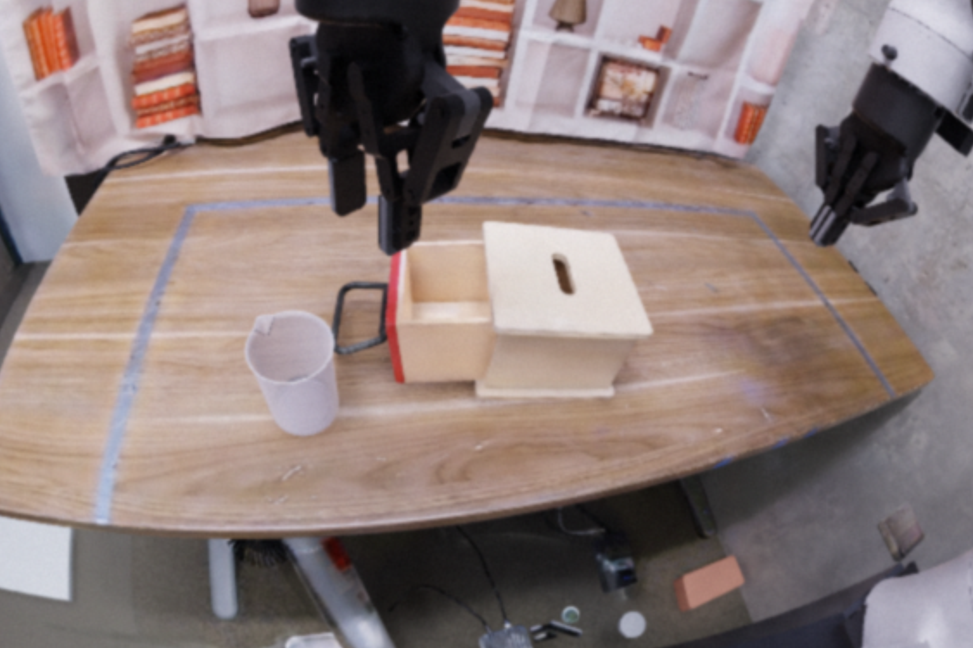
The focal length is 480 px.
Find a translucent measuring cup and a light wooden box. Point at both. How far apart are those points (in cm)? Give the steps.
Translucent measuring cup: at (306, 363), depth ≈ 41.9 cm
Light wooden box: at (553, 308), depth ≈ 42.2 cm
Difference across the image ≈ 24.0 cm
Depth difference = 42.2 - 41.9 = 0.3 cm
Straight-line distance = sqrt(difference across the image^2 + depth difference^2) = sqrt(24.0^2 + 0.3^2) = 24.0 cm
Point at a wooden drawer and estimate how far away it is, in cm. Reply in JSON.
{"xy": [415, 301], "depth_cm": 53.4}
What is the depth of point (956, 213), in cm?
63.4
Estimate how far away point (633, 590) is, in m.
1.126
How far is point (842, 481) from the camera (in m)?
0.885
